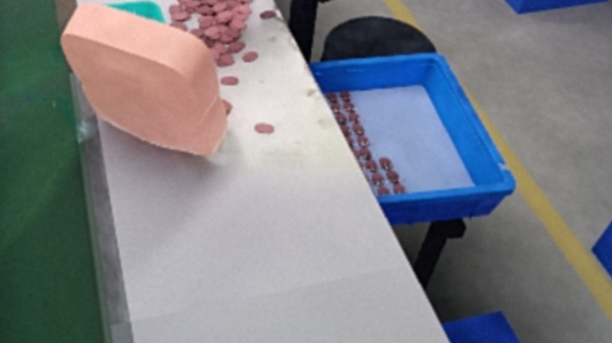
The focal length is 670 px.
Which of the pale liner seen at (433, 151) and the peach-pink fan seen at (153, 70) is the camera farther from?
The pale liner is farther.
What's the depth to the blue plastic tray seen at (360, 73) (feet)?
It's about 5.0 feet away.
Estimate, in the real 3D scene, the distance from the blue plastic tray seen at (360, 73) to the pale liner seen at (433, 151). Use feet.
Estimated: 0.8 feet.
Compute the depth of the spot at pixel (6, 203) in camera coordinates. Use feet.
About 3.2 feet from the camera.
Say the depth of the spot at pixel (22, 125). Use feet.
The spot at pixel (22, 125) sits about 3.6 feet away.
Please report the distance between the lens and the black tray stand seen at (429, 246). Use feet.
4.8 feet, roughly.
